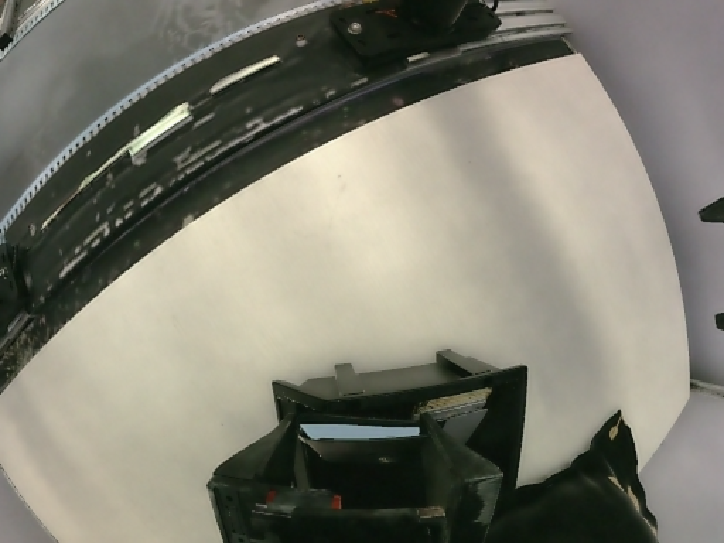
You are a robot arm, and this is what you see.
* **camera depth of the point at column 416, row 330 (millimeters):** 262
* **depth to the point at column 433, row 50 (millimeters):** 269
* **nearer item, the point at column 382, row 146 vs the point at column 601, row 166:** point at column 382, row 146
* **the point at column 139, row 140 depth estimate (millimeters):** 220
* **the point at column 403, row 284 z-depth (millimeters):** 261
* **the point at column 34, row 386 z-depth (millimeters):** 198
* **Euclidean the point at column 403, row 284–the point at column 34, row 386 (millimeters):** 436
